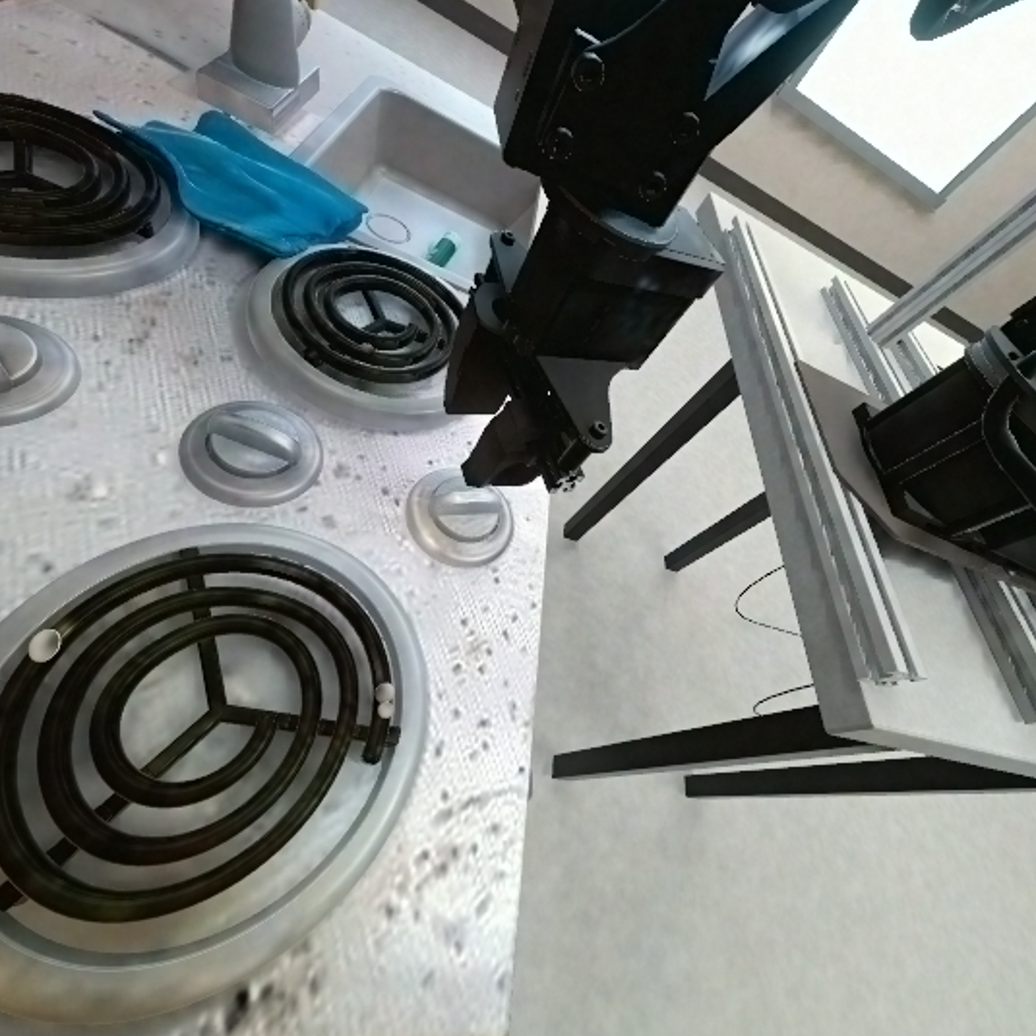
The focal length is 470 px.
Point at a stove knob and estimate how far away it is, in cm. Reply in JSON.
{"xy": [473, 508], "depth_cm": 22.1}
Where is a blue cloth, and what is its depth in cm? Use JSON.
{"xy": [256, 192], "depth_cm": 26.4}
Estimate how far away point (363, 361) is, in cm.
24.0
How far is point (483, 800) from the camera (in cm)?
17.7
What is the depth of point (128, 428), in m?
0.191
